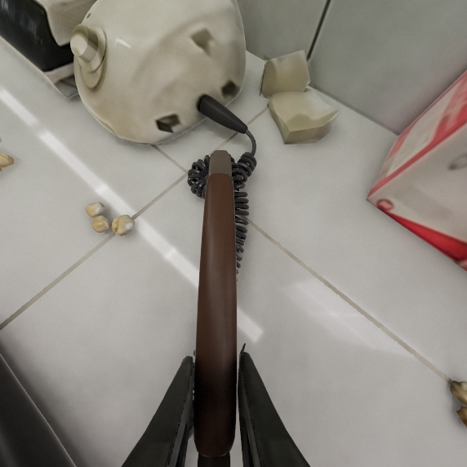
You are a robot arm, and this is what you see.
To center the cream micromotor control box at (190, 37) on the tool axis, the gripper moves 1.9 cm left and 16.9 cm up.
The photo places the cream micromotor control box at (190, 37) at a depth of 14.6 cm.
